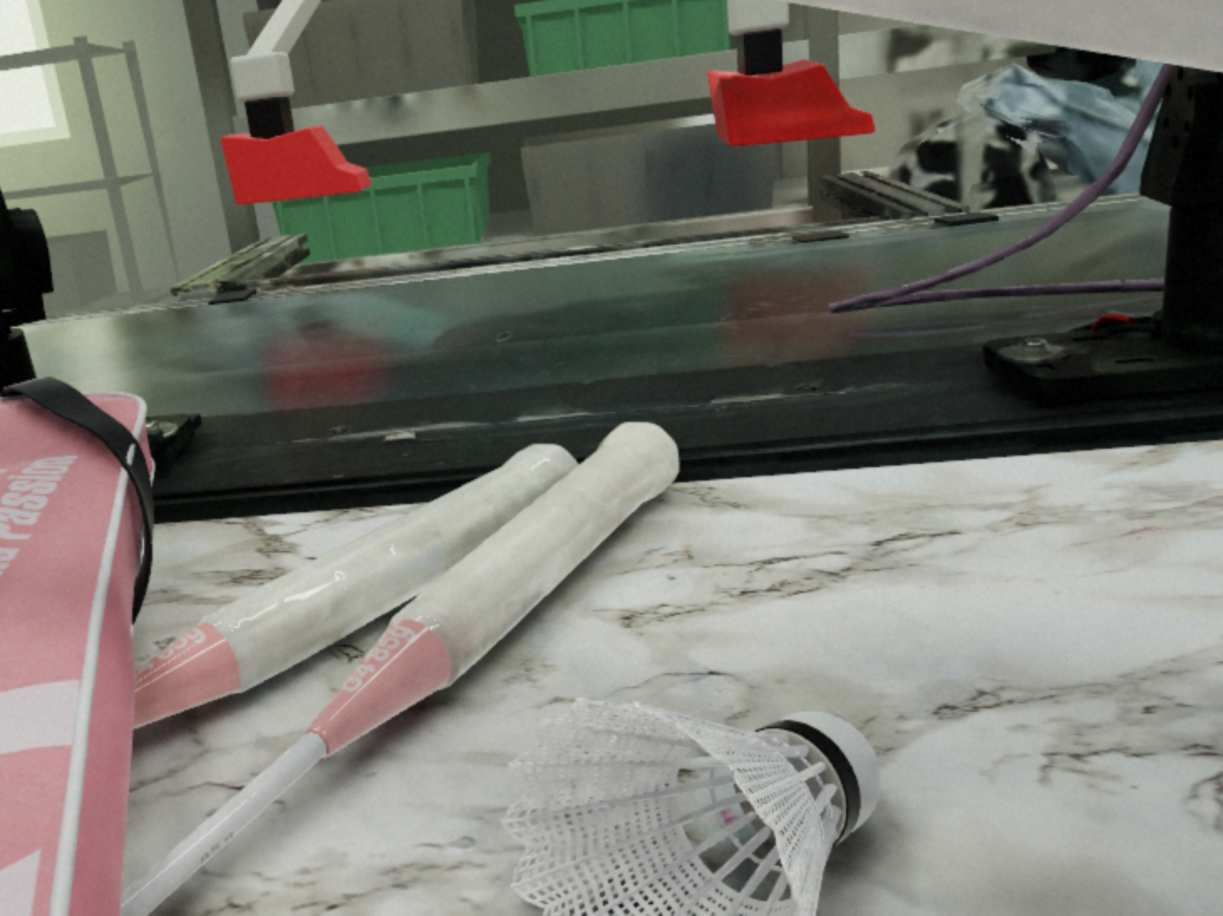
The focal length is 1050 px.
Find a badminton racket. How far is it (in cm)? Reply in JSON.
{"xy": [624, 464], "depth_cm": 39.1}
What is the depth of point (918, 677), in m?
0.282
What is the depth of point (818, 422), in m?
0.478
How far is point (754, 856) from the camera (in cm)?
22.0
